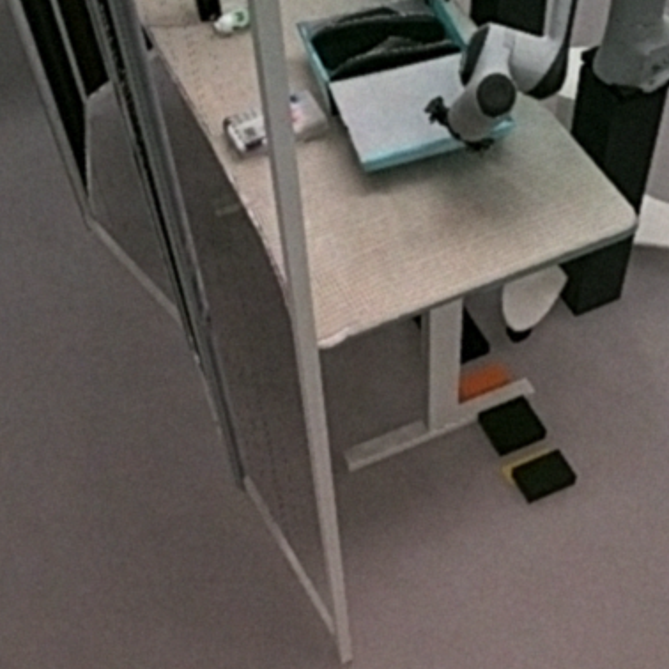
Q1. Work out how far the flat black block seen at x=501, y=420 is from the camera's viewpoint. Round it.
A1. From the look of it, the flat black block seen at x=501, y=420 is 2.6 m from the camera.

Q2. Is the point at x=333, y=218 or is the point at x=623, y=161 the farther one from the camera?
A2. From the camera's viewpoint, the farther of the point at x=333, y=218 and the point at x=623, y=161 is the point at x=623, y=161.

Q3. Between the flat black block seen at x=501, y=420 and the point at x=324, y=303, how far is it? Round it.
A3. The Euclidean distance from the point at x=324, y=303 to the flat black block seen at x=501, y=420 measures 0.8 m.

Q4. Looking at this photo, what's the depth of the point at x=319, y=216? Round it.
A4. In this image, the depth of the point at x=319, y=216 is roughly 2.2 m.

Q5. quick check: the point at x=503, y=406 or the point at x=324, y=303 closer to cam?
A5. Measured from the camera, the closer of the point at x=503, y=406 and the point at x=324, y=303 is the point at x=324, y=303.

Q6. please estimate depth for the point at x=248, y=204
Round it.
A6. Along the camera's viewing axis, the point at x=248, y=204 is 2.2 m out.

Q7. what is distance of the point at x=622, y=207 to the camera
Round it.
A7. The distance from the camera to the point at x=622, y=207 is 2.1 m.

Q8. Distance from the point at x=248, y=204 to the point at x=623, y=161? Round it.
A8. Measured point to point, the point at x=623, y=161 and the point at x=248, y=204 are 0.9 m apart.

